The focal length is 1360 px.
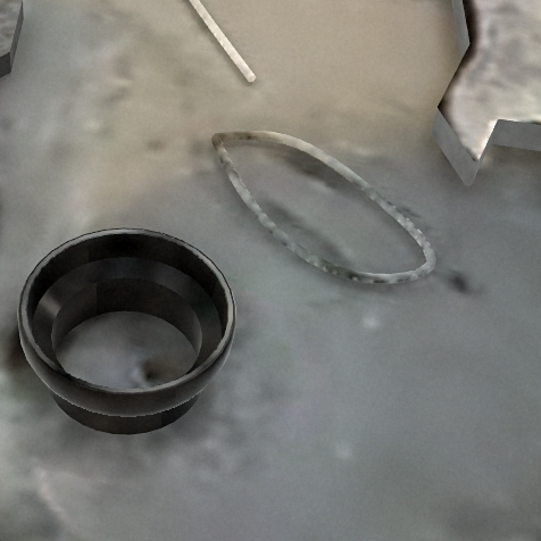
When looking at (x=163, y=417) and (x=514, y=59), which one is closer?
(x=163, y=417)

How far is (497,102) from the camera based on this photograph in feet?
0.99

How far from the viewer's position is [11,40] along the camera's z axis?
0.30 metres

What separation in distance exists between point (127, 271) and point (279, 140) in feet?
0.19

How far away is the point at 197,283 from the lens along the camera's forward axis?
0.26m

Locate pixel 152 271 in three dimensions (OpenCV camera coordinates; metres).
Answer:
(-0.022, 0.000, 0.257)

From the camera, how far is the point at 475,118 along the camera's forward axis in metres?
0.30

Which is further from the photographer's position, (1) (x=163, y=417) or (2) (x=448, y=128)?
(2) (x=448, y=128)

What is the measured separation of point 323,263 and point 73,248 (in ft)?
0.17

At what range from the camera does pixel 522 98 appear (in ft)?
1.00

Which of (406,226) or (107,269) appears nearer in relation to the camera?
(107,269)

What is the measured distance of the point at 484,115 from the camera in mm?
300

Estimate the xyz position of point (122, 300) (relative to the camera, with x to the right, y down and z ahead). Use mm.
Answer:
(-28, 6, 261)

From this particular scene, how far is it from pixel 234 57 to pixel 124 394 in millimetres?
111

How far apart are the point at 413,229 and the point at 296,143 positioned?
1.33 inches

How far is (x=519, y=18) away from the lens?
32.4cm

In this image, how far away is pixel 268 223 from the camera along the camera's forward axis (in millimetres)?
280
